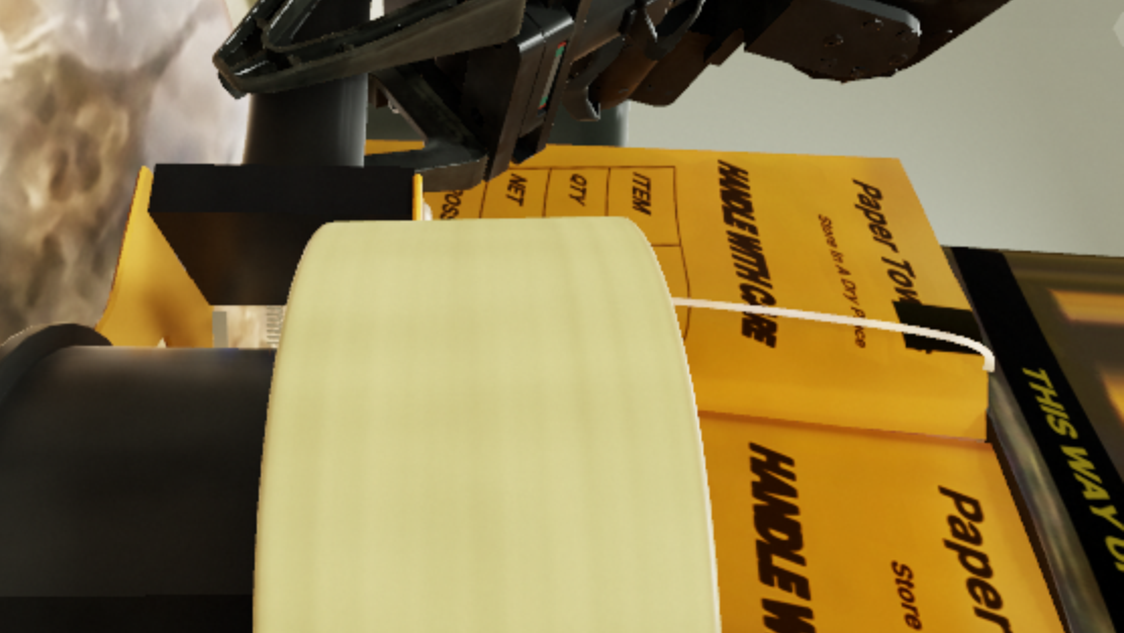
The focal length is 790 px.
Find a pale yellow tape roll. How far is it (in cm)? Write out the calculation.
Pixel: (459, 587)
Edges: (256, 513), (711, 513)
Size in pixels = 711 − 256 = 455 px
Real size ≈ 4.8 cm
Depth = focal length × real size / size in pixels = 790 × 4.8 / 455 = 8.3 cm
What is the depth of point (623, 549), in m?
0.082
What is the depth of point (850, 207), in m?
1.142
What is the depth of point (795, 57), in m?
0.295
